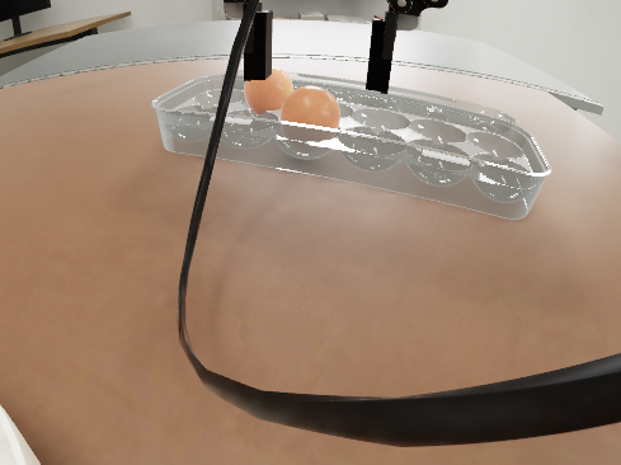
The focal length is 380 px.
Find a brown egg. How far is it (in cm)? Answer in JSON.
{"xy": [309, 106], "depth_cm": 23.0}
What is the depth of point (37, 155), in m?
0.289
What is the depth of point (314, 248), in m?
0.197
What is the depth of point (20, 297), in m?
0.162
